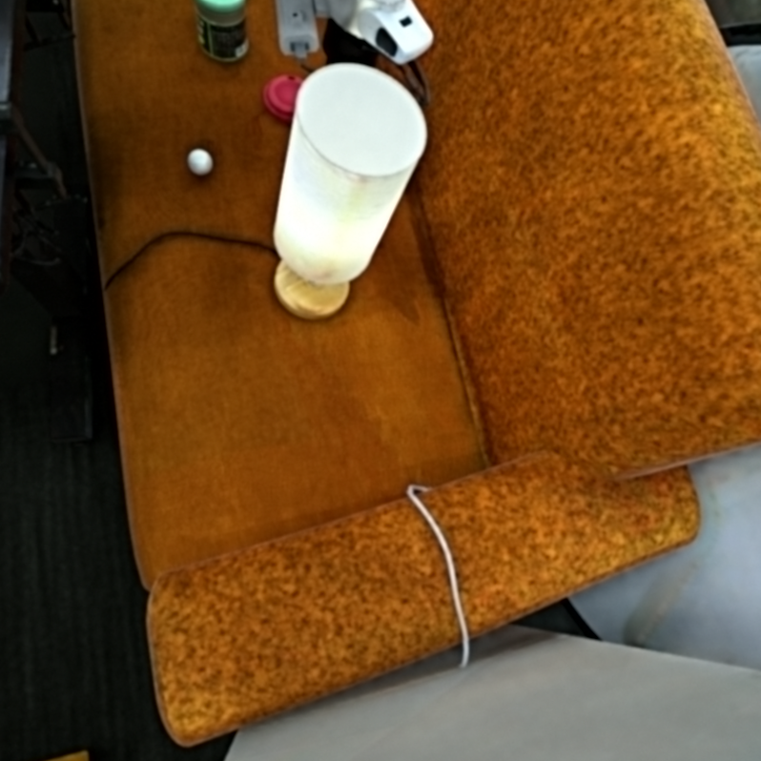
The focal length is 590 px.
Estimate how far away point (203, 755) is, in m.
1.143
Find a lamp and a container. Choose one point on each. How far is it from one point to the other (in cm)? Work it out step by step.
Lamp: pixel (348, 139), depth ~ 76.4 cm
Container: pixel (221, 43), depth ~ 103.2 cm
Difference in the image plane ~ 38.0 cm
Depth difference = 103.2 - 76.4 = 26.8 cm
Straight-line distance = sqrt(difference in the image plane**2 + depth difference**2) = sqrt(38.0**2 + 26.8**2) = 46.5 cm
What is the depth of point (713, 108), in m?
0.693
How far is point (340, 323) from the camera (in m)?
0.983
